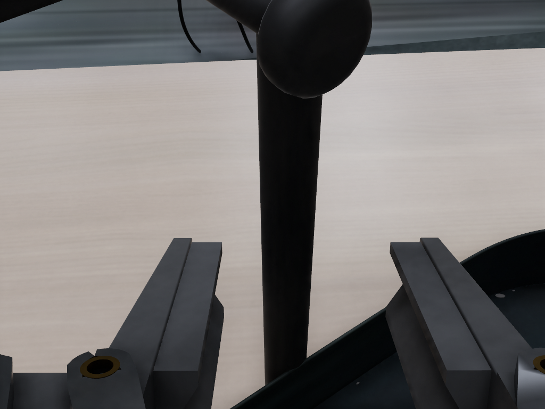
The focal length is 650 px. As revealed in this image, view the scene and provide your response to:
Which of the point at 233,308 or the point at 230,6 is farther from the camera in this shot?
the point at 233,308

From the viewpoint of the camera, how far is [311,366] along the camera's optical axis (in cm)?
18.8

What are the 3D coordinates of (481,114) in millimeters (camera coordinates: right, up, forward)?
(104, 45, 322)

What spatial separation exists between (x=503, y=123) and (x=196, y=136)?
0.491 feet

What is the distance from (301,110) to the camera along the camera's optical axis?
11.9 cm

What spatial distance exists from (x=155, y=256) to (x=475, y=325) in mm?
157

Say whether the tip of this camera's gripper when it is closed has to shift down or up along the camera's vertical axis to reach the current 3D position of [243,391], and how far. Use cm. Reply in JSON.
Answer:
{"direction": "down", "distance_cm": 4.3}

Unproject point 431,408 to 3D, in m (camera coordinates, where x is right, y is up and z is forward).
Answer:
(0.031, -0.039, 0.124)

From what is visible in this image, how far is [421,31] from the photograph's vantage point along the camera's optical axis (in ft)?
4.430

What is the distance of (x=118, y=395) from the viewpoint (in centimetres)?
9.3

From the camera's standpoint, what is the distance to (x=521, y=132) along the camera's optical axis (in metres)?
0.311

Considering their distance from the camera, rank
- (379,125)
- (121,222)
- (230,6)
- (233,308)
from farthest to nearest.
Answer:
(379,125) > (121,222) > (233,308) > (230,6)

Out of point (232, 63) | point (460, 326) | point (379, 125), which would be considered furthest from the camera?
point (232, 63)

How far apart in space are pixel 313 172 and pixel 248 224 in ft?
0.446

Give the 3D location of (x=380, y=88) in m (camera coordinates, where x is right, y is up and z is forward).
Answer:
(0.056, 0.060, 0.337)

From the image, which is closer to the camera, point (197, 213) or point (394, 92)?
point (197, 213)

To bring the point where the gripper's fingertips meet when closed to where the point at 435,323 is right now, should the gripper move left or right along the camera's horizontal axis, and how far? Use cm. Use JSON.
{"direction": "right", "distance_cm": 2.3}

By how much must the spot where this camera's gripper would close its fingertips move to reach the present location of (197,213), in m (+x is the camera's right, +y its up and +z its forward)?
(-0.040, 0.015, 0.106)

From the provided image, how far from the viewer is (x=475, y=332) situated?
11.8cm

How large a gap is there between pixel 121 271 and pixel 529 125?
0.674 feet

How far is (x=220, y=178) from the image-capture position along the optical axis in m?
0.287

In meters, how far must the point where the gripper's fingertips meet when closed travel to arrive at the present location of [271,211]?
0.033

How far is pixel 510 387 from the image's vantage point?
0.102 meters

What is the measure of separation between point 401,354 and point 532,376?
0.052 metres

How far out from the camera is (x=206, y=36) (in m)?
1.326

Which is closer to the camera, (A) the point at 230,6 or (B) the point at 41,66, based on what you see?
(A) the point at 230,6
